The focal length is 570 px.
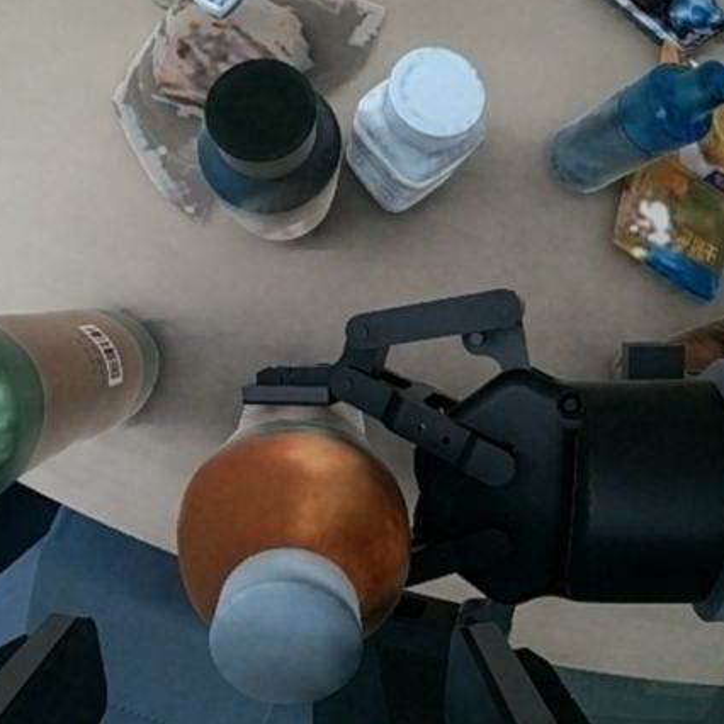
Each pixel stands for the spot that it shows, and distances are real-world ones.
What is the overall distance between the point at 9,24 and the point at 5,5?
1.8 centimetres

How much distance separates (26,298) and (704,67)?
0.368 metres

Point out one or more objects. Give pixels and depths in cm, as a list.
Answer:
- drink bottle [80,369]: 19.7 cm

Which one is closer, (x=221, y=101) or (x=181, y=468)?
(x=221, y=101)

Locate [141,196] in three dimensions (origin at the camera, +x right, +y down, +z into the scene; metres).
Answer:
(-0.125, -0.094, 0.297)

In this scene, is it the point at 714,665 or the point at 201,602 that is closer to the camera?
the point at 201,602

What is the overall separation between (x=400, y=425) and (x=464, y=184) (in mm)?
184

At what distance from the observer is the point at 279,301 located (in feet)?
1.014

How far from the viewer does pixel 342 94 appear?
30.1 centimetres

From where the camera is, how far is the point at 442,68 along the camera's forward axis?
19.6 centimetres

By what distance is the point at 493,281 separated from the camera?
31.8 centimetres

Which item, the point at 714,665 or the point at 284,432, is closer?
the point at 284,432

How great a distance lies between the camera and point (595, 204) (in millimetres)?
319

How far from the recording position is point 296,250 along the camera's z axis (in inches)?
12.09

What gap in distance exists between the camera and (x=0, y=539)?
45.8cm

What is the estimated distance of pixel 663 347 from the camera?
8.38 inches

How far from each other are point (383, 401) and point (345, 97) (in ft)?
0.655

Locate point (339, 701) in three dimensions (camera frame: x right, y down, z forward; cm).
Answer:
(-1.6, 31.9, 46.8)
